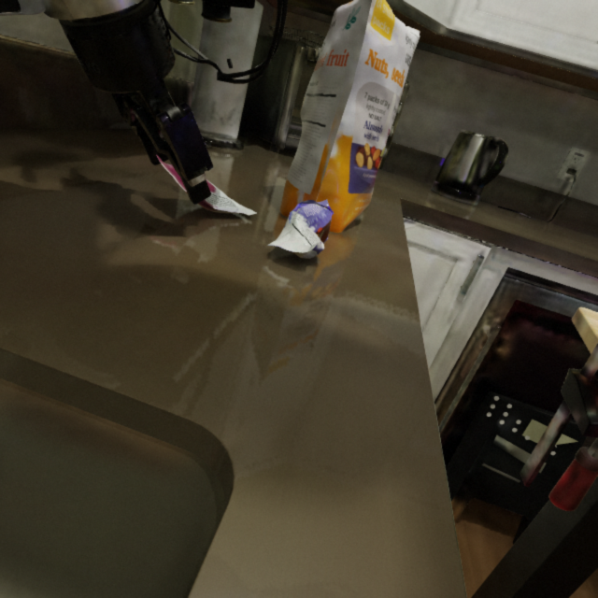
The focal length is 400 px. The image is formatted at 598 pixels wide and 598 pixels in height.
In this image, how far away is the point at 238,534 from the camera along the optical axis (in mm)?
143

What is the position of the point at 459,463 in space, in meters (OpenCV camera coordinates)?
(0.496, 0.511, 1.228)

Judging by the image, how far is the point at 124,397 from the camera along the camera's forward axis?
0.614 ft

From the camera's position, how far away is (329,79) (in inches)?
19.37

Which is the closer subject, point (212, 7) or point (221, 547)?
point (221, 547)

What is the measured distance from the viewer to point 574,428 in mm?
1164

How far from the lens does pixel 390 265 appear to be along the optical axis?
481 mm

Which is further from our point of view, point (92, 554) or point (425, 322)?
point (425, 322)

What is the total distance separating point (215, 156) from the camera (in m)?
0.83

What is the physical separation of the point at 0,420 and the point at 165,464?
0.324 ft

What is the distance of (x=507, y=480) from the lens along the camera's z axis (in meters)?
1.22

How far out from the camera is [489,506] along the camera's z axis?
1402 millimetres

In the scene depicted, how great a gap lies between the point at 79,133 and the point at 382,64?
1.668ft

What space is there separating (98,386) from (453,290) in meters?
1.05

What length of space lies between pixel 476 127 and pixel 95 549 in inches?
66.02

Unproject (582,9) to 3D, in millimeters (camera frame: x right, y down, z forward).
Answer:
(766, -782, 1071)

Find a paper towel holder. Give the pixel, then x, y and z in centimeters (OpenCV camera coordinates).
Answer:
(234, 142), at (-16.0, -38.6, 97.6)

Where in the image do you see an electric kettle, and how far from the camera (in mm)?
(476, 154), 1248 mm

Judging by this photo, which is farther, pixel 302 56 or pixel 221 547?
pixel 302 56
